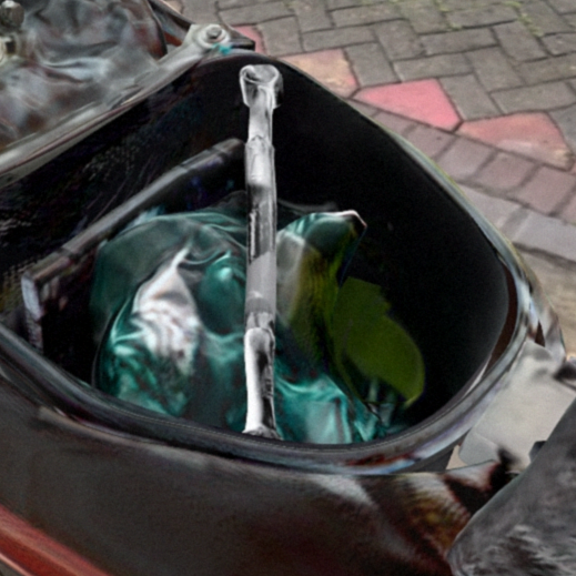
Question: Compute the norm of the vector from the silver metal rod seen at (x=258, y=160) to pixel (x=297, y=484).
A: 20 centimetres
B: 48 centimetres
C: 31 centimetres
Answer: A

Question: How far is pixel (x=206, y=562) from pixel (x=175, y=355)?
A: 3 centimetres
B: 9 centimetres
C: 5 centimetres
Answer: B

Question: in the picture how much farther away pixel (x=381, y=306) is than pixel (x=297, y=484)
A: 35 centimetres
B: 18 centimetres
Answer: B

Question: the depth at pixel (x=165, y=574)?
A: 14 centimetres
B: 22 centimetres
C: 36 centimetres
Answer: C

